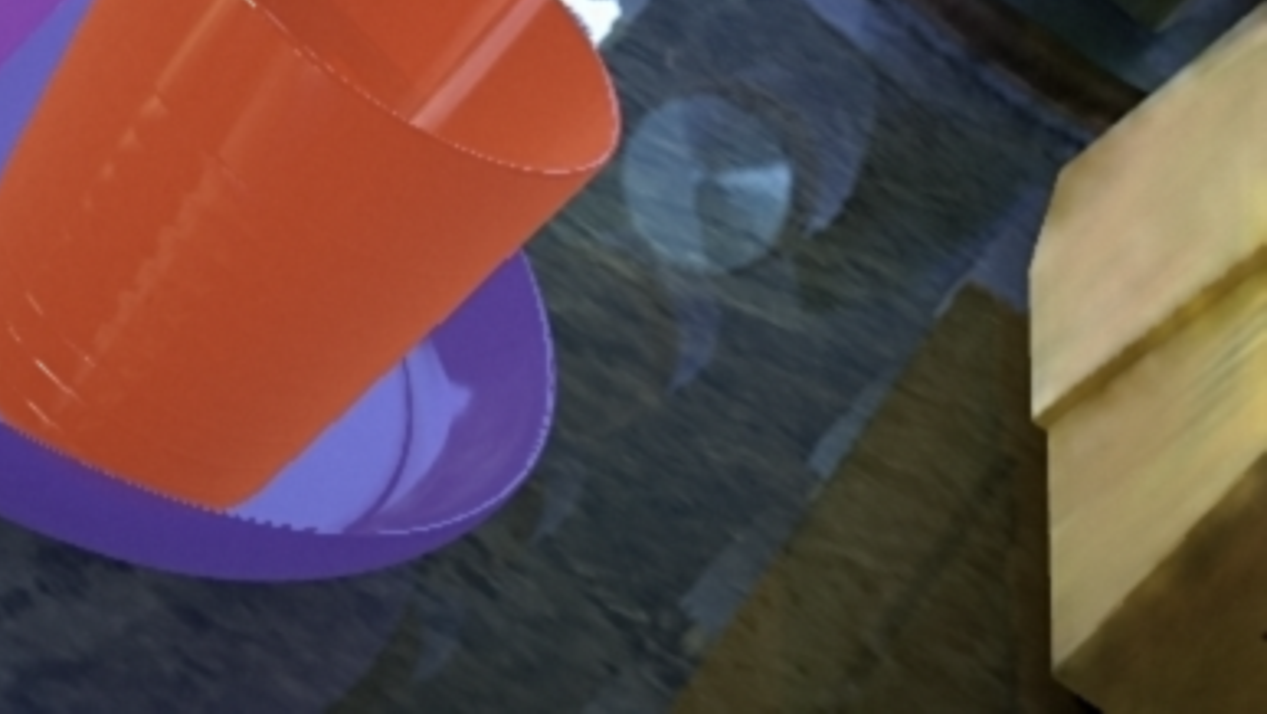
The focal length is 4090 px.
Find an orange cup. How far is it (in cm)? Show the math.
Position in the image: (234, 139)
Opposite edges: (59, 64), (471, 291)
Size in pixels = √((471 − 59)² + (291 − 64)²) = 470 px
Physical size ≈ 6.7 cm
Distance = focal length × physical size ÷ size in pixels = 4090 × 6.7 ÷ 470 = 58.3 cm
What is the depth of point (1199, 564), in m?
0.717
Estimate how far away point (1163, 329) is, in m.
0.777
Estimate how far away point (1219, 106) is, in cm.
81.7
